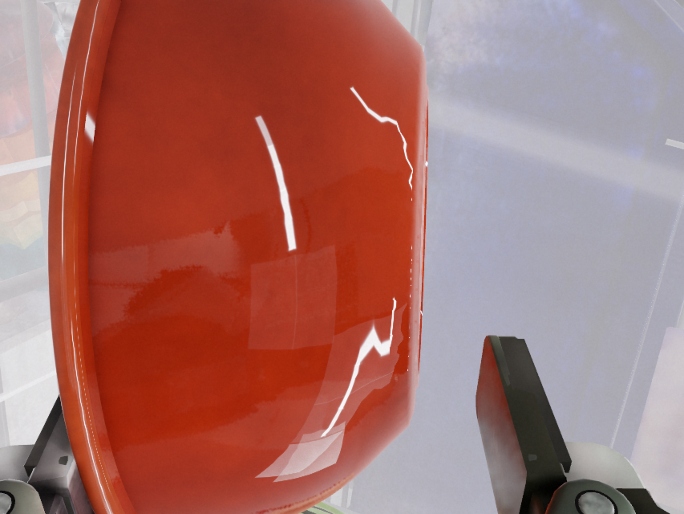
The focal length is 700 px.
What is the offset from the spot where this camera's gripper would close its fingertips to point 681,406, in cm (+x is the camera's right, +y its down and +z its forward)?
(12.3, 3.1, 8.9)

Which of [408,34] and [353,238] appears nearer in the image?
[353,238]

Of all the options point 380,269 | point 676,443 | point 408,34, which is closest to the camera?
point 380,269

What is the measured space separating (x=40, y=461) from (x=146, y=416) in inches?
0.67

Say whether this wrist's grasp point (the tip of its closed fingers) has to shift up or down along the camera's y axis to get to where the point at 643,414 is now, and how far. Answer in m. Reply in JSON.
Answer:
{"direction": "down", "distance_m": 0.035}

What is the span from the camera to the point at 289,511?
0.477ft

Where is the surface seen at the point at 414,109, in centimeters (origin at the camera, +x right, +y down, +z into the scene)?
(1.4, -2.8, 13.3)

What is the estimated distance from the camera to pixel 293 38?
0.119 meters

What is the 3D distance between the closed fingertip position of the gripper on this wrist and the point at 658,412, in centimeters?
15.3

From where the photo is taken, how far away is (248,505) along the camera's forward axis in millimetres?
133

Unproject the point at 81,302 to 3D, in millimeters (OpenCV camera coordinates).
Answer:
(-39, 7, 104)

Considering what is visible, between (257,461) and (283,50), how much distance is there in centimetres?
7.1

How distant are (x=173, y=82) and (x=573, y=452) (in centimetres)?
8.7

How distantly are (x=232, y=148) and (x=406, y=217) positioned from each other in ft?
0.115

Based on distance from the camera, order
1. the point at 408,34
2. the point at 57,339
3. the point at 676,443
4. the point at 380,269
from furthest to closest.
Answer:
1. the point at 676,443
2. the point at 408,34
3. the point at 380,269
4. the point at 57,339

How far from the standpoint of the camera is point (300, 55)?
0.118 meters

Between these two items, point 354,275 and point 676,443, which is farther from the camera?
point 676,443

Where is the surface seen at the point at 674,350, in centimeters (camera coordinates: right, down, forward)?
(11.1, 3.1, 23.4)

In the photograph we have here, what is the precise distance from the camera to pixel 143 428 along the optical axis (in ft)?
0.371

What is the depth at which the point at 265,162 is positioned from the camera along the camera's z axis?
0.111 metres

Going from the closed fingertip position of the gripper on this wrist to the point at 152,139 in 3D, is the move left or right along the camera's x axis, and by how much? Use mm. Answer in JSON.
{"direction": "left", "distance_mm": 21}

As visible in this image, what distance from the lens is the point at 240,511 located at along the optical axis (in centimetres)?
13.4

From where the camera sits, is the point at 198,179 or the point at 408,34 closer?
the point at 198,179

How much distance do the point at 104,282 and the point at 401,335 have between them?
0.179 feet

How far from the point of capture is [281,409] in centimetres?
11.9

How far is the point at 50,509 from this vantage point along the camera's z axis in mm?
104
